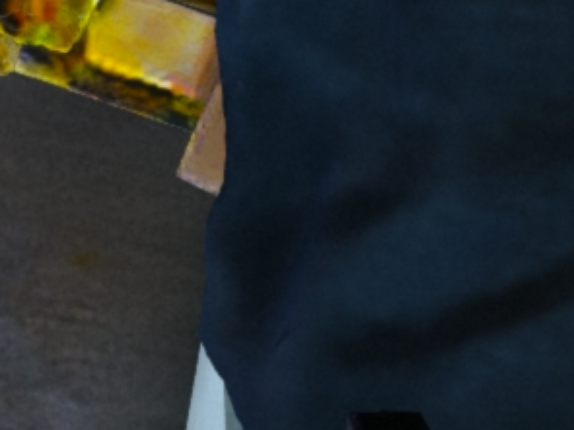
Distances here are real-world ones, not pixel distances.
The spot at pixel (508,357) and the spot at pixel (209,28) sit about 408 mm from each other.
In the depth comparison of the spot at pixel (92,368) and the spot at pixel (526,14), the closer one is the spot at pixel (526,14).
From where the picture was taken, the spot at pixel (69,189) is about 915 mm away.
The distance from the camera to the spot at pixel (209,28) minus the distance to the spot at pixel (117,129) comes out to -344 mm.
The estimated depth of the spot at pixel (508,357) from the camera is 184 mm.
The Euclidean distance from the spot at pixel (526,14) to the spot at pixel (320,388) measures 73 mm.
